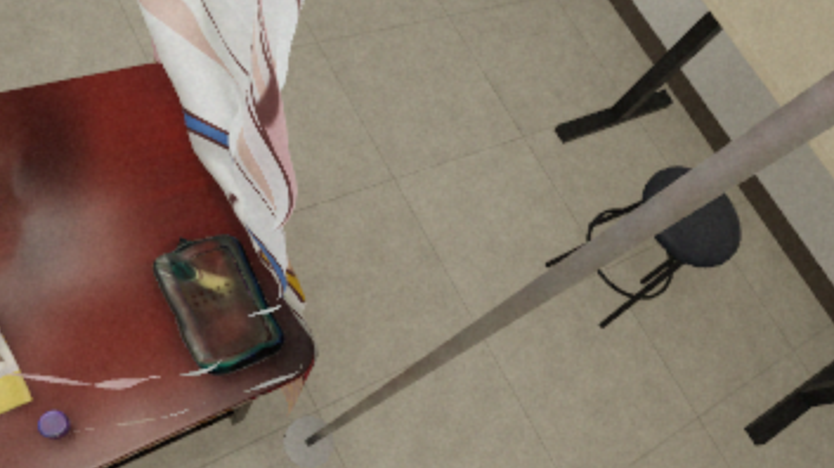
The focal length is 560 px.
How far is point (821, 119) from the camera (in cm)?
26.2
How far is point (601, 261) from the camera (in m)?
0.409
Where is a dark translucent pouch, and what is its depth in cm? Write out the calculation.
Location: (230, 291)
Endpoints: (188, 241), (247, 366)
Size in the image = sqrt((247 - 188)^2 + (366 - 241)^2) = 138 px
Physical size ≈ 21.0 cm
Depth = focal length * physical size / size in the image = 560 * 21.0 / 138 = 85.2 cm
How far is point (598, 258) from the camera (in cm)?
40.8
